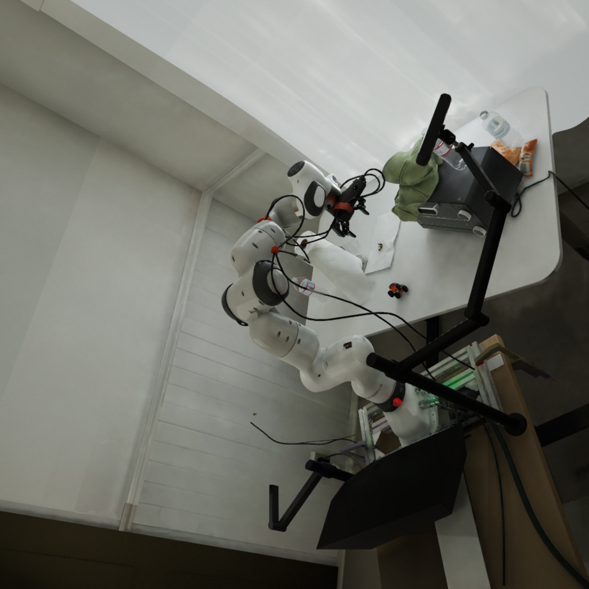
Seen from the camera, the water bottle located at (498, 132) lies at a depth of 1.84 meters.
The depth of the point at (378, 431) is 1.86 meters.
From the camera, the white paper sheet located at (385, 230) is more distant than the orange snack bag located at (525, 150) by 0.48 meters.
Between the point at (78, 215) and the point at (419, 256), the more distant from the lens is the point at (78, 215).
